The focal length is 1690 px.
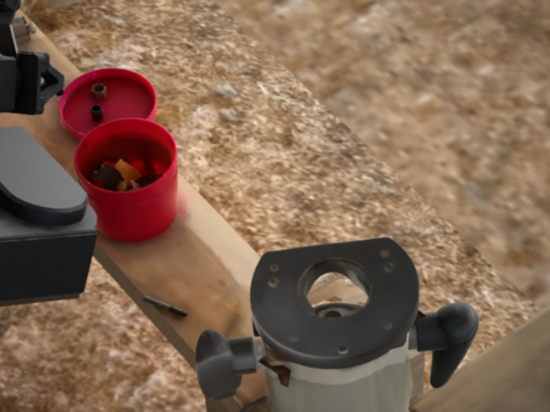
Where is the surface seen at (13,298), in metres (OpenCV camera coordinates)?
(-0.232, 0.082, 1.500)

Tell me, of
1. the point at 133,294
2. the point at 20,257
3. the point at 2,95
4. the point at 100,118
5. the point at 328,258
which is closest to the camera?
the point at 20,257

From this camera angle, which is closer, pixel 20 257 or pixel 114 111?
pixel 20 257

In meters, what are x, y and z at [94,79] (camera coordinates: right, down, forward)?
(-0.224, -0.157, 2.102)

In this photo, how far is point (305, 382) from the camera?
1.624m

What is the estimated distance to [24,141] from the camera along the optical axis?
1600mm

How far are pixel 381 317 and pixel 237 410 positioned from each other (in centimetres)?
31.5

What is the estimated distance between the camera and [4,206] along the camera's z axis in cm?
150.1

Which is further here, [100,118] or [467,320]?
[100,118]

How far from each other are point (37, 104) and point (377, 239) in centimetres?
42.9

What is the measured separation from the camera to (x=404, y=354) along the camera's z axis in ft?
5.305

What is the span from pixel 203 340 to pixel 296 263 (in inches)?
4.63

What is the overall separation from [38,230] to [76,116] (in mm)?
589

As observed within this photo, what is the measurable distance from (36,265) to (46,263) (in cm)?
1.0

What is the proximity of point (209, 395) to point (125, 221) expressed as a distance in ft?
1.047

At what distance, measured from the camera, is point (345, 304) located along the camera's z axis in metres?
1.643

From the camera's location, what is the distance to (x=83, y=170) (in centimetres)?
192.6

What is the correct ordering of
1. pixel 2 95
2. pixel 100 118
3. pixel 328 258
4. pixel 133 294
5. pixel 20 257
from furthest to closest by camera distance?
pixel 100 118, pixel 133 294, pixel 2 95, pixel 328 258, pixel 20 257

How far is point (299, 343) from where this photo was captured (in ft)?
5.003

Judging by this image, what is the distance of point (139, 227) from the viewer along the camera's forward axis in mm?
1904

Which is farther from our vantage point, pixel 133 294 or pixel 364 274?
pixel 133 294

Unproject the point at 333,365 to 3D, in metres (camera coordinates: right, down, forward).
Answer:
(0.052, 0.143, 1.520)

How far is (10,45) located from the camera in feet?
5.938
